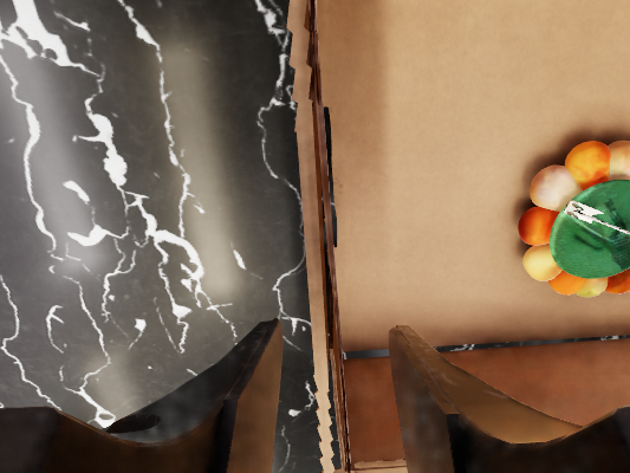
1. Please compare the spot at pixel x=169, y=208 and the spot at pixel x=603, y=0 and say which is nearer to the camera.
the spot at pixel x=603, y=0
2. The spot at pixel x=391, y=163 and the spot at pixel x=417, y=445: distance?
4.4 in
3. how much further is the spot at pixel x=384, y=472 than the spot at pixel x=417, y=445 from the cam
3.0 in
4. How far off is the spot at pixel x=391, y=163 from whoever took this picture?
7.5 in
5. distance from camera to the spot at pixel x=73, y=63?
7.0 in
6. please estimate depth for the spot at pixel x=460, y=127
7.2 in
